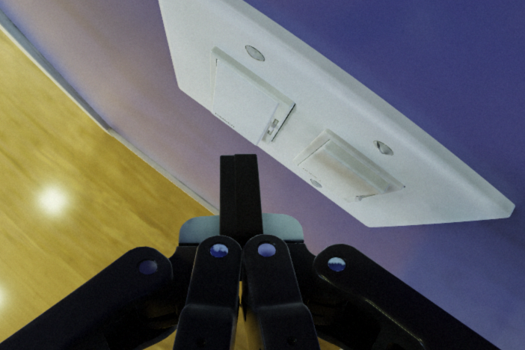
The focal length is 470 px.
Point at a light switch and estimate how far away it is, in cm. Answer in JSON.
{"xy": [247, 121], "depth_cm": 19.1}
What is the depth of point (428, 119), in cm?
11.2
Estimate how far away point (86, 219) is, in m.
1.323
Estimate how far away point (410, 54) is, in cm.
9.5
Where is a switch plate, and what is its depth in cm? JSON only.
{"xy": [336, 98], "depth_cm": 12.6}
